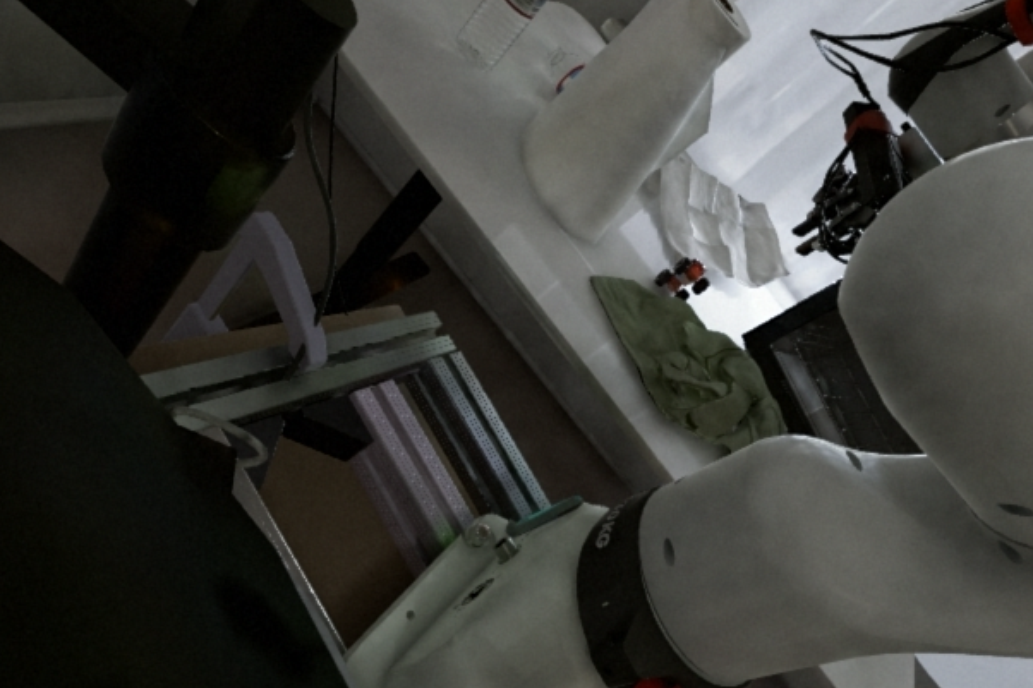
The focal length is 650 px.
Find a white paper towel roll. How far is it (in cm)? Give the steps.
Pixel: (644, 81)
Opposite edges: (543, 206), (736, 3)
Size in the image = sqrt((736 - 543)^2 + (206 - 3)^2) = 280 px
Real size: about 34.8 cm
Distance from the camera = focal length * real size / size in the image = 650 * 34.8 / 280 = 80.8 cm
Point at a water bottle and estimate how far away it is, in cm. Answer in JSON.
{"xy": [500, 18], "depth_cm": 84.2}
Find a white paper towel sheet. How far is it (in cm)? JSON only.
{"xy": [747, 256], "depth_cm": 119.1}
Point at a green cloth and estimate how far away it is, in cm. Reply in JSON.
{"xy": [687, 362], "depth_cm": 83.8}
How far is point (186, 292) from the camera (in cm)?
126.7
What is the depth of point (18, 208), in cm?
113.0
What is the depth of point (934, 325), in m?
0.199
